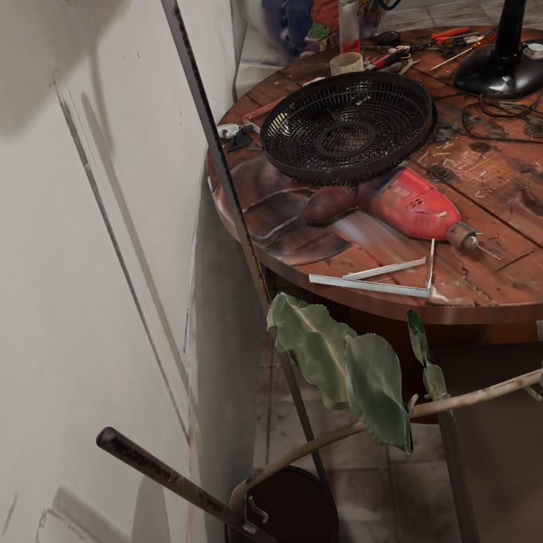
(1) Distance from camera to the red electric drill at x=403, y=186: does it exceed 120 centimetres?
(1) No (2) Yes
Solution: 1
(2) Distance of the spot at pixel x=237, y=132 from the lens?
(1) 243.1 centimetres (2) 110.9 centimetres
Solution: 2
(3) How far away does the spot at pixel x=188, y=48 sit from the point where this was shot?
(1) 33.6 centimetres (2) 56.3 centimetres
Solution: 2
